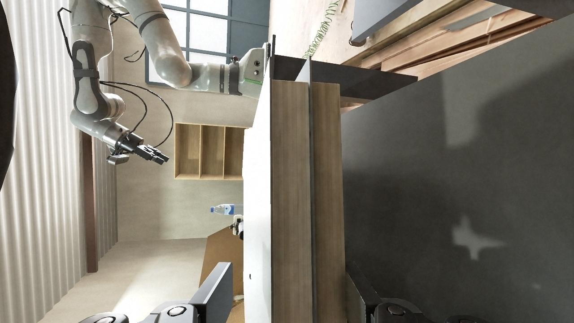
What's the distance between the grey board at (280, 209) and the plastic water bottle at (222, 207)?
Approx. 126.2 cm.
Which one's further back, the grey board at (280, 209) or the plastic water bottle at (222, 207)?
The plastic water bottle.
Which is more close to camera, the surface at (345, 306) or the surface at (424, 34)?
The surface at (345, 306).
